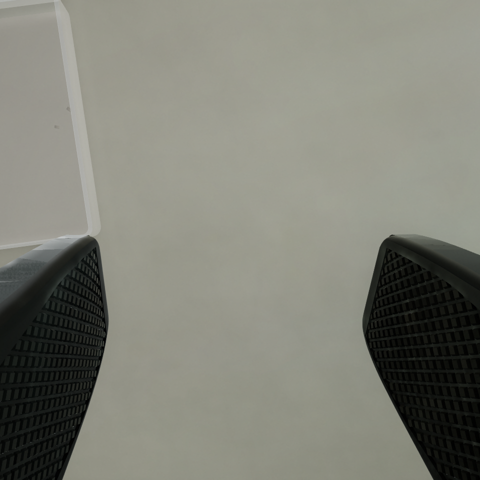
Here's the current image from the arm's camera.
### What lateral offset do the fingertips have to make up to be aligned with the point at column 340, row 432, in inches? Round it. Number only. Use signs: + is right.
+2

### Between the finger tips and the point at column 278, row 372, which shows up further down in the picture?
the point at column 278, row 372

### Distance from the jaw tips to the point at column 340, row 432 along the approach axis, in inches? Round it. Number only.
2

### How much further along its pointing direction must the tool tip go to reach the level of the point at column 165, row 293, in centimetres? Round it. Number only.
8

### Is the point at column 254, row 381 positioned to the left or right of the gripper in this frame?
right

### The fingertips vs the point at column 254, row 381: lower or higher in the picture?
higher

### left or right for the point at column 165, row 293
left

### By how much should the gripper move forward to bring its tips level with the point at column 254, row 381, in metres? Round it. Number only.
0.06

